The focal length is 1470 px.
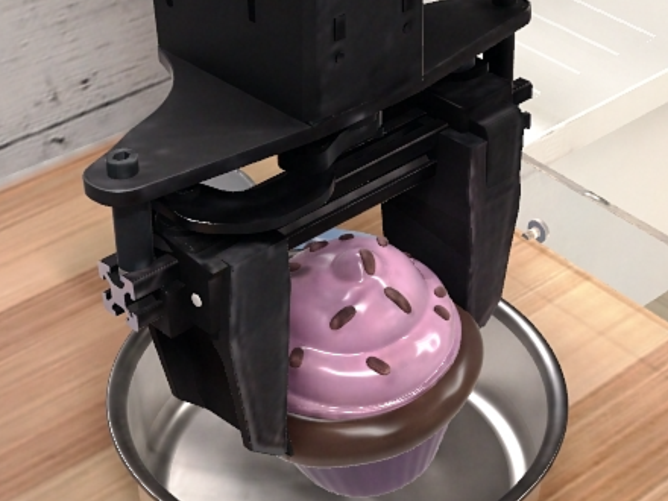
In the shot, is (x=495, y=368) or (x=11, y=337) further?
(x=11, y=337)

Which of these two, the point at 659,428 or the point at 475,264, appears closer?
the point at 475,264

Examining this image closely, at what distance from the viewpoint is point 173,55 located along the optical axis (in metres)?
0.275

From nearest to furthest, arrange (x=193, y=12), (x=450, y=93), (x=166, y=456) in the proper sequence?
1. (x=193, y=12)
2. (x=450, y=93)
3. (x=166, y=456)

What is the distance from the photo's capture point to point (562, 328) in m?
0.375

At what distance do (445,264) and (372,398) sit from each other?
3.7 cm

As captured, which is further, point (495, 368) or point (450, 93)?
point (495, 368)

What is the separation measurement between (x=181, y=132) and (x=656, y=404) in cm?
15.6

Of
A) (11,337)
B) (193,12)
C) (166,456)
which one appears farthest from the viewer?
(11,337)

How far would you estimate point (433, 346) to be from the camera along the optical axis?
0.924 feet

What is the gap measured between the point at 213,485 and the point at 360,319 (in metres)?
0.075

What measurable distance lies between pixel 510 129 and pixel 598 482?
0.093m

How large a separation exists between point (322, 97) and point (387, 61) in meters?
0.015

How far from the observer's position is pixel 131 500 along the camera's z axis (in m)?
0.330

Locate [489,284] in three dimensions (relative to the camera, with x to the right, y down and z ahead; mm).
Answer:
(32, 7, 302)

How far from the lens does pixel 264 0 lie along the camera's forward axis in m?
0.247

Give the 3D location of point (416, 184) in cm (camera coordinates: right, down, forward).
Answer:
(1.6, -1.3, 28.6)

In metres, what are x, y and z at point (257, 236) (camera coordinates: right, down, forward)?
(-0.013, -0.002, 0.251)

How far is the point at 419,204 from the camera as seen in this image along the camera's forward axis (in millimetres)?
298

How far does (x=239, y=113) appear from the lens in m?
0.256

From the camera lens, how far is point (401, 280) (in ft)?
0.922

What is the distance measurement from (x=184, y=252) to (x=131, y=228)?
0.034 ft

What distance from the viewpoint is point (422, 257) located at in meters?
0.304
